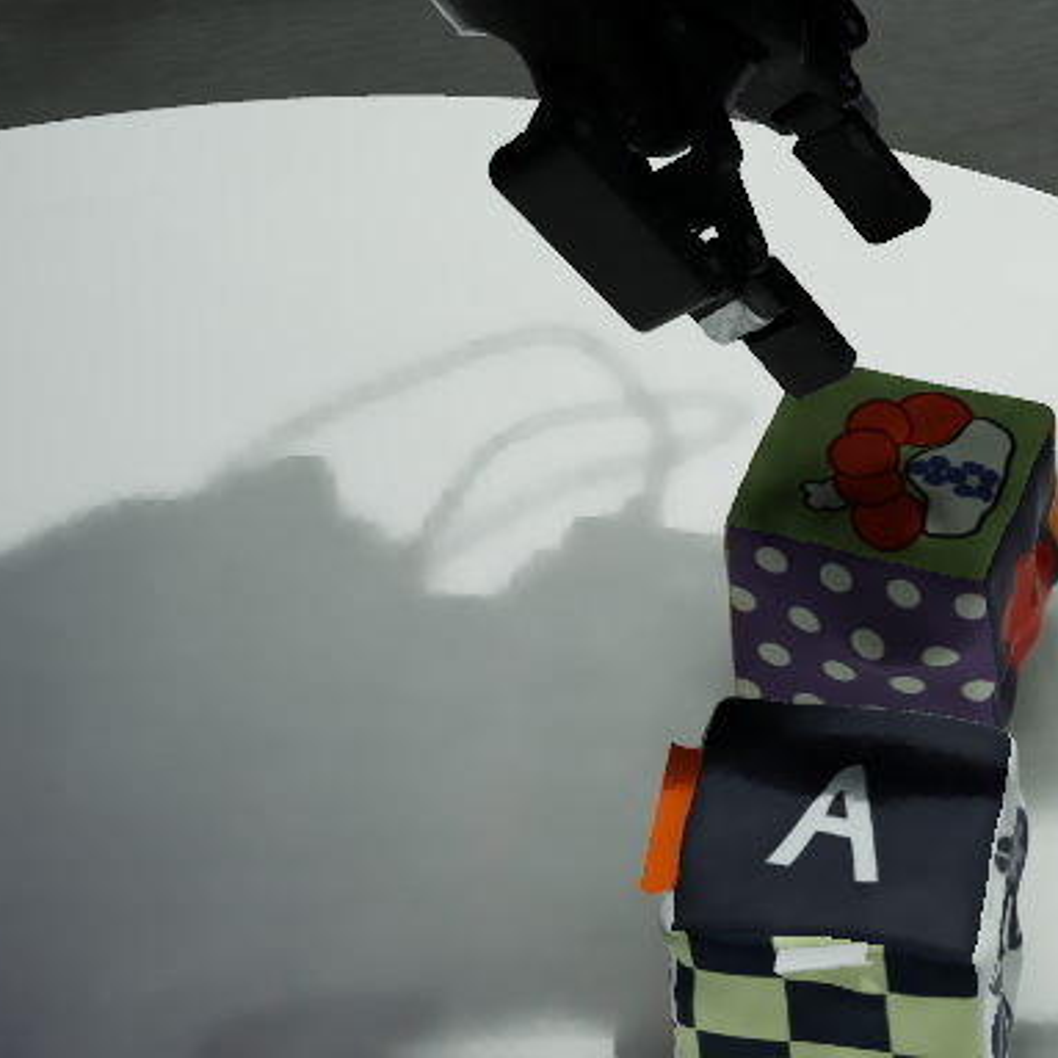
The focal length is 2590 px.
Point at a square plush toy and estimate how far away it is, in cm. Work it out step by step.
Location: (805, 813)
Edges: (644, 877), (1021, 877)
Size in the image = 1021 - 644 = 377 px
Actual size ≈ 9.6 cm
Distance from the camera = focal length · actual size / size in the image = 2590 · 9.6 / 377 = 66.0 cm
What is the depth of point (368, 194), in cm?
95.6
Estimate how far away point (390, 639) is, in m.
0.782
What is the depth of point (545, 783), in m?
0.737
